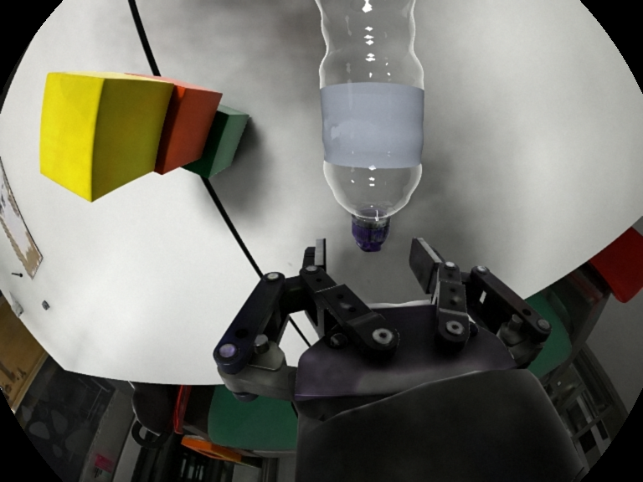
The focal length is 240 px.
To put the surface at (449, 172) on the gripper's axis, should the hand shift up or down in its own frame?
Up.
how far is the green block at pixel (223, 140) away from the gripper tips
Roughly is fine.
5 inches.
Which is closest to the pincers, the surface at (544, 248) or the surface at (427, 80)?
The surface at (427, 80).
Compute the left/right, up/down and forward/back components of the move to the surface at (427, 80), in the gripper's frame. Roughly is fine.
Right: 2 inches, up: 5 inches, forward: 2 inches.
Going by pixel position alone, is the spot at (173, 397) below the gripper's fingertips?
Yes.
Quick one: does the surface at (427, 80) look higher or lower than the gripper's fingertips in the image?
Higher.
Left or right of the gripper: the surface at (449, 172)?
Right.
